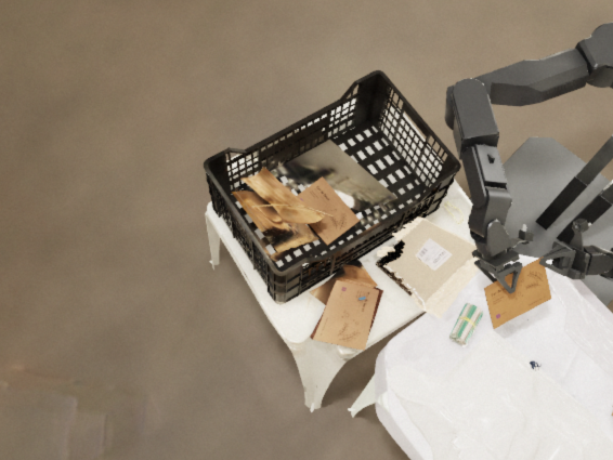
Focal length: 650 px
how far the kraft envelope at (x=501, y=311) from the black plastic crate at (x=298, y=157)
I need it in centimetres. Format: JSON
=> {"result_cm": 75}
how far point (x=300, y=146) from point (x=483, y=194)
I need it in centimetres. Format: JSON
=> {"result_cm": 65}
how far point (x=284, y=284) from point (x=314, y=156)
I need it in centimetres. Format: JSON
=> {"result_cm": 49}
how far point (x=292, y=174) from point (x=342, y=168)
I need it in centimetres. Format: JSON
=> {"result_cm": 15}
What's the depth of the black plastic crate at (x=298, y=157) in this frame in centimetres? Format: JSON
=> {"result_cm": 196}
